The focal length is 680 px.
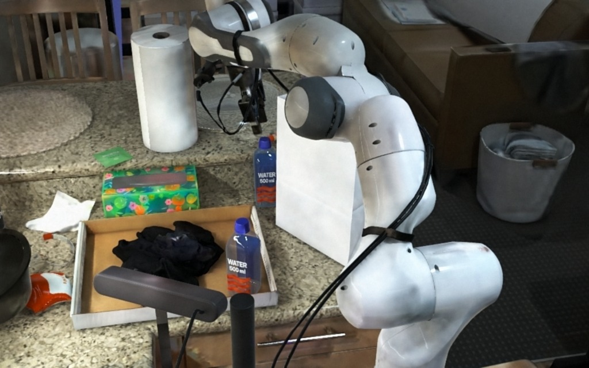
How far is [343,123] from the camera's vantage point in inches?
43.09

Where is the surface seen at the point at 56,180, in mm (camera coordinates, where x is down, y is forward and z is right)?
(-9, 1677, -584)

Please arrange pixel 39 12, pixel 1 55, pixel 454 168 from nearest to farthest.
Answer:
1. pixel 39 12
2. pixel 1 55
3. pixel 454 168

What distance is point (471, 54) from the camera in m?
3.071

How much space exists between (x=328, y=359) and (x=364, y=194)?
2.060ft

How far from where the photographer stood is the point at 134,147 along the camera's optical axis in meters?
1.737

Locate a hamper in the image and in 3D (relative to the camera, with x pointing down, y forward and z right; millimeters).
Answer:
(510, 181), at (-9, 3056, 964)

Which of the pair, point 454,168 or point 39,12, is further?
point 454,168

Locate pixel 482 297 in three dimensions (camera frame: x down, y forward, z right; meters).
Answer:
(0.167, 1.003, 0.275)

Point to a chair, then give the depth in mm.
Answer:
[19, 5], 2438 mm

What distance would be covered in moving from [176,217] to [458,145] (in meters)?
2.012

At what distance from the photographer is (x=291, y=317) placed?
1416 mm

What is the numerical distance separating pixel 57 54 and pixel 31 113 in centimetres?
88.8

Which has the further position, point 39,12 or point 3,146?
point 39,12

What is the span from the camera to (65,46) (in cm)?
254.0

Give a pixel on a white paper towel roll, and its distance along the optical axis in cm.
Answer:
(169, 66), 159.6 cm

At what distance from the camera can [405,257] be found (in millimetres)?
985

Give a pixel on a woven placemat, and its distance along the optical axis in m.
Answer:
(22, 115), 1.859 m

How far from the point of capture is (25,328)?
4.446 feet

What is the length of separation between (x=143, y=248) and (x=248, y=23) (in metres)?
0.530

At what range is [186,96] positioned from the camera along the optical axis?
1.665 metres

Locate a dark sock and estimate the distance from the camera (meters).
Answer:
[187,244], 1.487 meters
